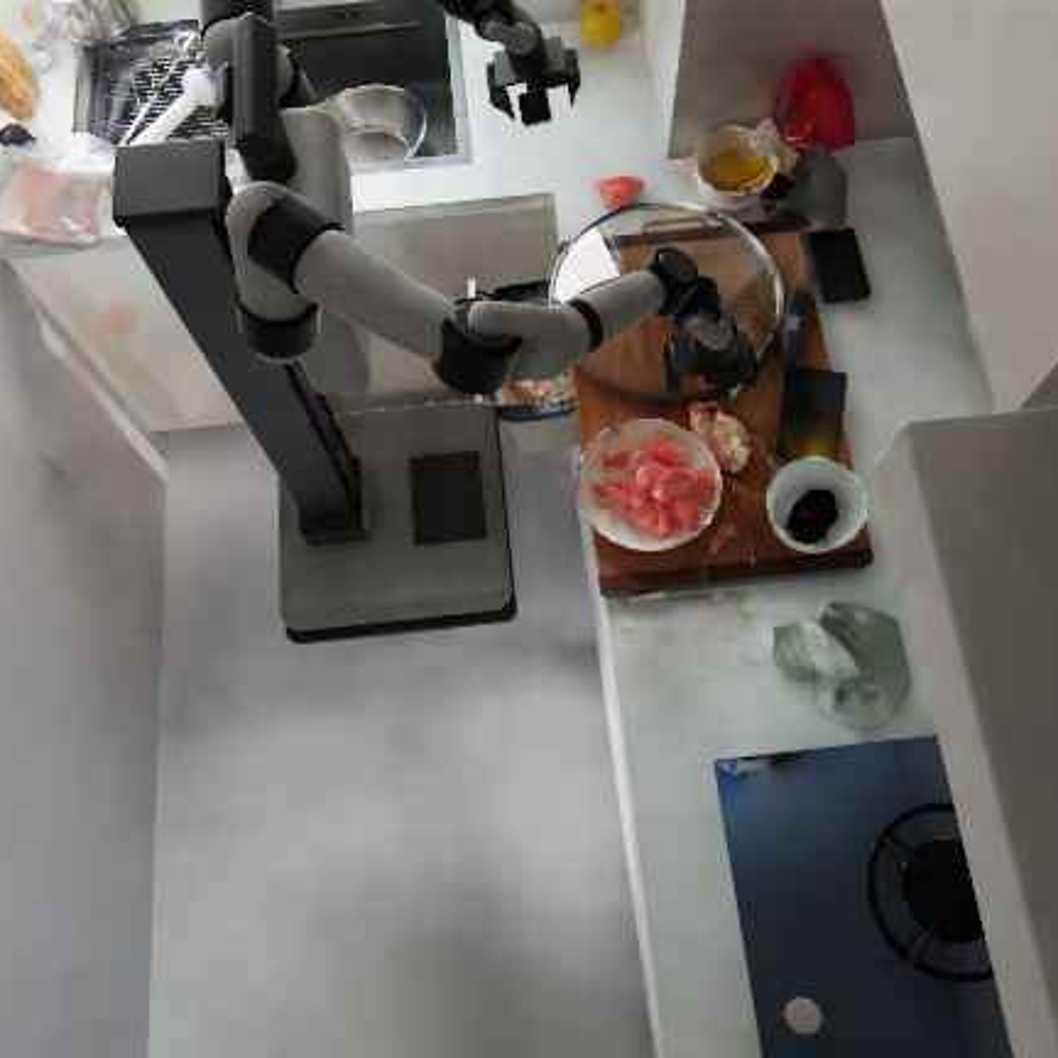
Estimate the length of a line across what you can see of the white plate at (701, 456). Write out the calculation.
True size ≈ 19.9 cm
Edges: (600, 533), (697, 436)
Size in the image = √((697 - 600)² + (533 - 436)²) = 137 px
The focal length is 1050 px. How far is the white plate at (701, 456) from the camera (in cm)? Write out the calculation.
Depth = focal length · true size / size in the image = 1050 · 19.9 / 137 = 152.5 cm
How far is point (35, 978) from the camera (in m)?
1.626
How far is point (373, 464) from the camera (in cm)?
222.8
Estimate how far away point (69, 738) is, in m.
1.825
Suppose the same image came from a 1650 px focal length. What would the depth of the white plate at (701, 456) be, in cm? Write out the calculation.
Depth = focal length · true size / size in the image = 1650 · 19.9 / 137 = 239.7 cm
